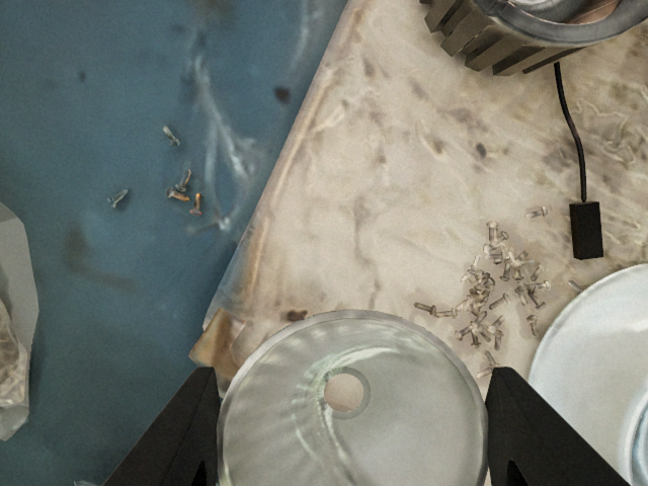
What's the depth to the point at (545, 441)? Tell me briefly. The depth of the point at (545, 441) is 3 inches.
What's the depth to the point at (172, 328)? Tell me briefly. The depth of the point at (172, 328) is 8 inches.
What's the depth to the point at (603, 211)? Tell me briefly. The depth of the point at (603, 211) is 8 inches.
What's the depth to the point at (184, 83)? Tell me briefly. The depth of the point at (184, 83) is 8 inches.
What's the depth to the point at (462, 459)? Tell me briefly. The depth of the point at (462, 459) is 4 inches.
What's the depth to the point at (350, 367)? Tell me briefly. The depth of the point at (350, 367) is 5 inches.
